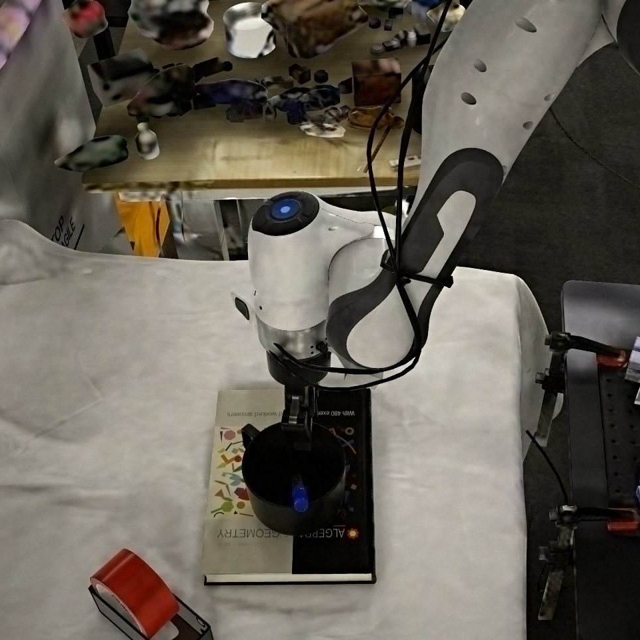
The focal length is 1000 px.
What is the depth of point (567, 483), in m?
2.141
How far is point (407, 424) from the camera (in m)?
1.381
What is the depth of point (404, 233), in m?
0.911
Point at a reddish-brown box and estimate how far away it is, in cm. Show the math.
Pixel: (371, 83)
Edge pixels: (352, 84), (401, 80)
Apparent size = √((401 - 352)² + (84 - 80)²) = 49 px
Physical size ≈ 8.5 cm
Distance = focal length · physical size / apparent size = 1000 · 8.5 / 49 = 173.5 cm
